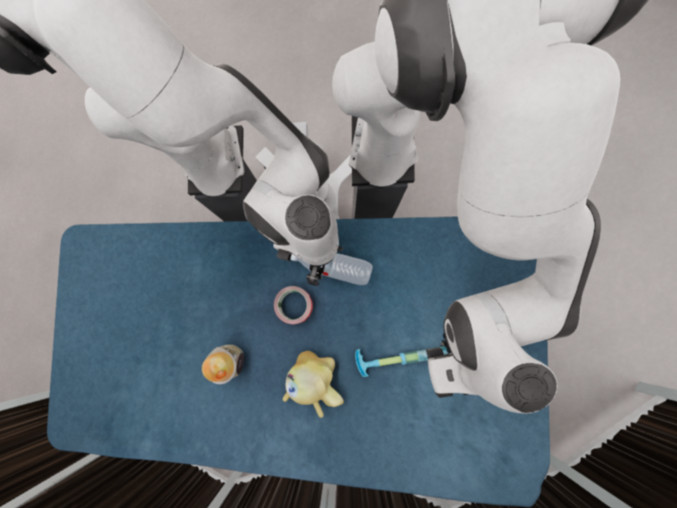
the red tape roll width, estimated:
11 centimetres
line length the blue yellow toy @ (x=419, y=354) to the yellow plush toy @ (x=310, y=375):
29 centimetres
